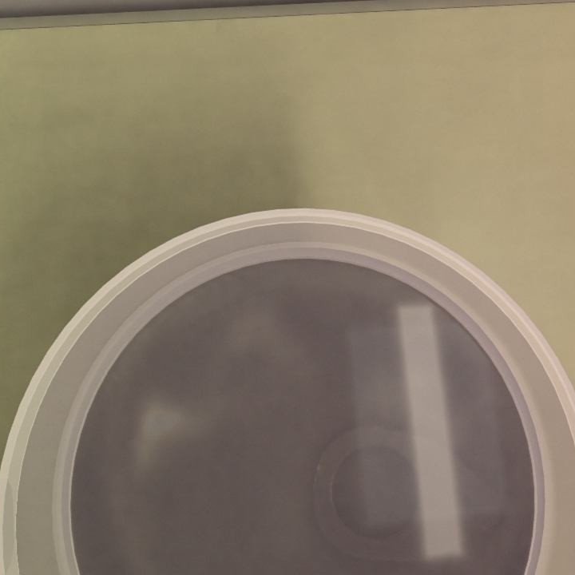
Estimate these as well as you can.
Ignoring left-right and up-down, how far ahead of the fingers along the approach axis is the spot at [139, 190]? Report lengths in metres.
0.066 metres in the pointing direction.
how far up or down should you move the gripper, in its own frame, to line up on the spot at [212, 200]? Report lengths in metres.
The up/down move of the end effector in its own frame that lines it up with the spot at [212, 200] is 0.056 metres up.
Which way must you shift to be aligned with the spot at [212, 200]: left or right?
Should be left.
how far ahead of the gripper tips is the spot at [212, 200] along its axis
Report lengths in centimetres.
Close to 6.5 centimetres.
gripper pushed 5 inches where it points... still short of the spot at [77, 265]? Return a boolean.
false
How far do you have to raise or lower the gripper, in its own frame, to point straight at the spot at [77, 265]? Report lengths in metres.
The gripper's vertical error to the spot at [77, 265], expressed in its own frame, is 0.038 metres up.
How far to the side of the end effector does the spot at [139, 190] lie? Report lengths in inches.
1.8 inches left to line up with the spot at [139, 190].
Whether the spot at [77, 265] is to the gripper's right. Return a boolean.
false
